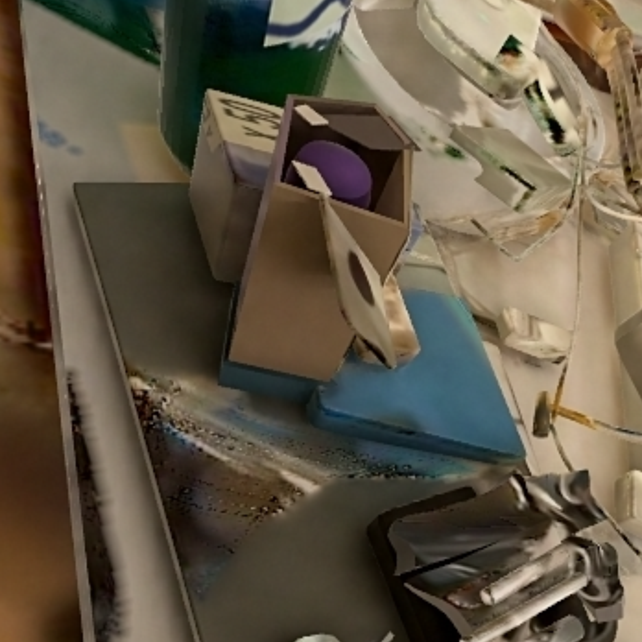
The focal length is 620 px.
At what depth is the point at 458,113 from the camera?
0.335 meters

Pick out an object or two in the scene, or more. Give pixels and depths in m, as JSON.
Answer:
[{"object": "open brown box", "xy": [285, 285], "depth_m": 0.182}, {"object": "crumpled grey scrap", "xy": [548, 487], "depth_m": 0.202}]

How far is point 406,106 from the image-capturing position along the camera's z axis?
29.0 centimetres

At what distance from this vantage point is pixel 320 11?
9.16 inches

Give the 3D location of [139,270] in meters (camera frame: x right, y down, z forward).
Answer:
(-0.059, -0.014, 0.247)

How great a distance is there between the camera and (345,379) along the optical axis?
222 millimetres

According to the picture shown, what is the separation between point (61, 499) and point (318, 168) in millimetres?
98

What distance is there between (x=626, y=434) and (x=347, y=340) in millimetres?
113

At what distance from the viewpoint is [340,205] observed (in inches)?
6.23

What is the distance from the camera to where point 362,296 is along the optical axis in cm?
15.4

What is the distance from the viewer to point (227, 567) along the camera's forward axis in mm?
187

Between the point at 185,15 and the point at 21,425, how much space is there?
0.174 m

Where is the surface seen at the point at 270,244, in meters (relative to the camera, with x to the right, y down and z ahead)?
(-0.010, -0.017, 0.171)

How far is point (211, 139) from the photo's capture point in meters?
0.231
